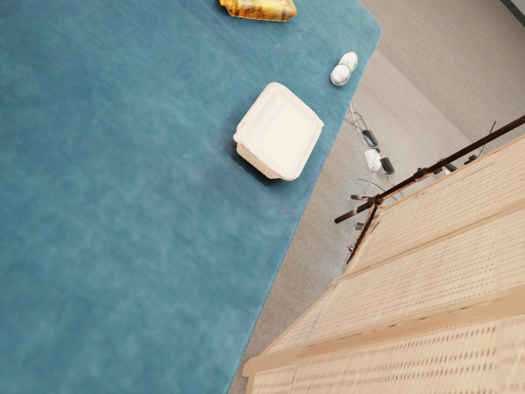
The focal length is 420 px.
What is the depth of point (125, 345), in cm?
47.5
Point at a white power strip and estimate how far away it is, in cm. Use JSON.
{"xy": [376, 157], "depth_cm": 221.5}
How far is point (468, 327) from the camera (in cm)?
74.1
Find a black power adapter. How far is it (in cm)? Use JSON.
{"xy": [382, 162], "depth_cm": 215.6}
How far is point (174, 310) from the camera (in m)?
0.52
